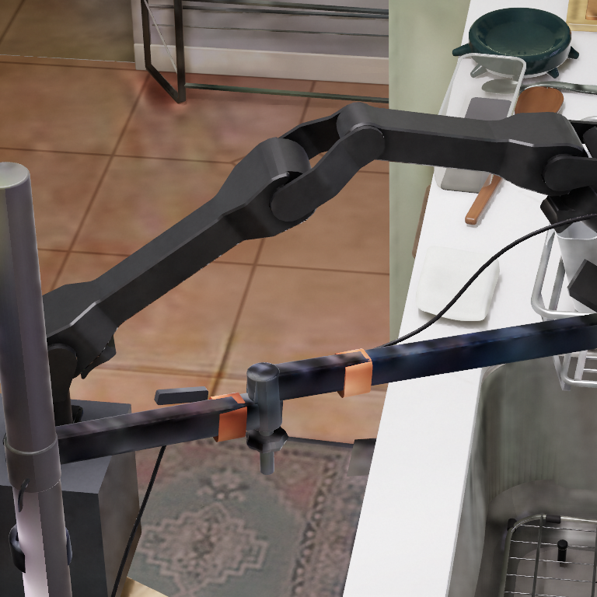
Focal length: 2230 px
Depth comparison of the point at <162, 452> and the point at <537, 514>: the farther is the point at <537, 514>.
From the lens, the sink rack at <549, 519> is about 2.4 m away.
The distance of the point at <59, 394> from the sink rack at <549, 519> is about 0.6 m.
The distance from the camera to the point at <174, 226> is 2.1 m.
